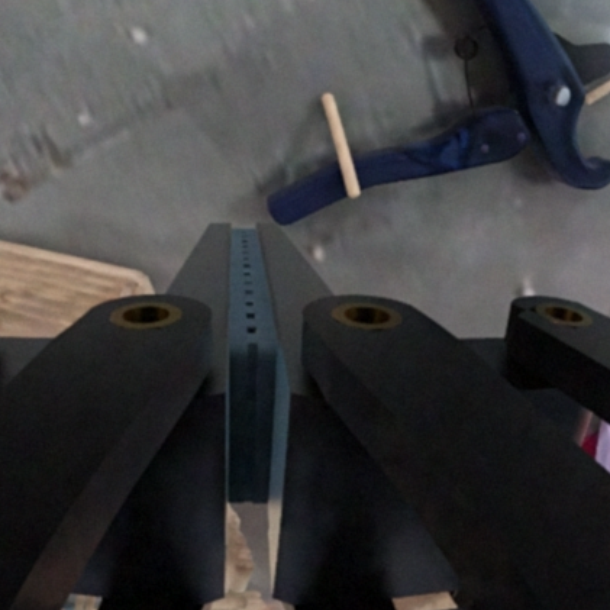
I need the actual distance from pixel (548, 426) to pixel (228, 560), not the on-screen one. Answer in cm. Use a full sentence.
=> The distance separating pixel (548, 426) and pixel (228, 560) is roughly 16.6 centimetres.
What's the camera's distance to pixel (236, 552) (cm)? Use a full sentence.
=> Pixel (236, 552) has a depth from the camera of 16.5 centimetres.
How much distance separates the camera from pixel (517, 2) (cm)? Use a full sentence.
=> From the viewpoint of this photo, pixel (517, 2) is 17.9 centimetres away.
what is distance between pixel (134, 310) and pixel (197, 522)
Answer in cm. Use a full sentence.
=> The real-world distance between pixel (134, 310) and pixel (197, 522) is approximately 2.0 centimetres.
